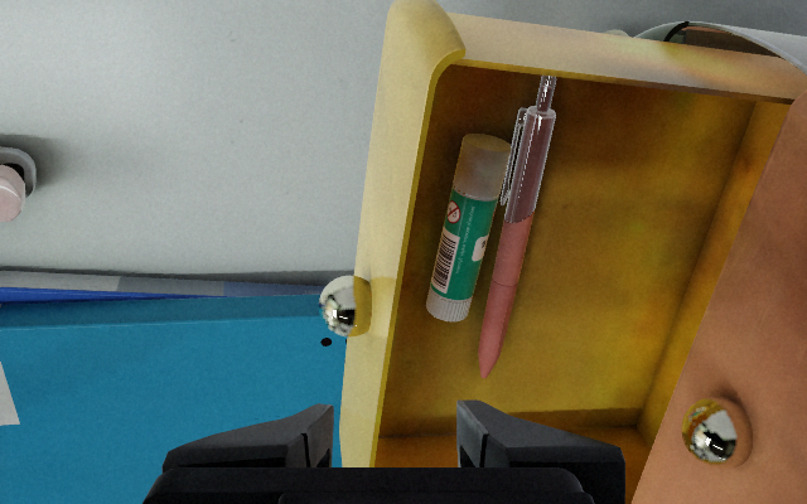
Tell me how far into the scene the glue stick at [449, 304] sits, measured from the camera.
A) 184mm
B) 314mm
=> B
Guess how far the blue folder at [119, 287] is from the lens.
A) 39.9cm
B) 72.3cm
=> A
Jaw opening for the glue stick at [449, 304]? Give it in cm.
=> 1.9cm
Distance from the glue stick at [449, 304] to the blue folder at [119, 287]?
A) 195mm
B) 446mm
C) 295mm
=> A
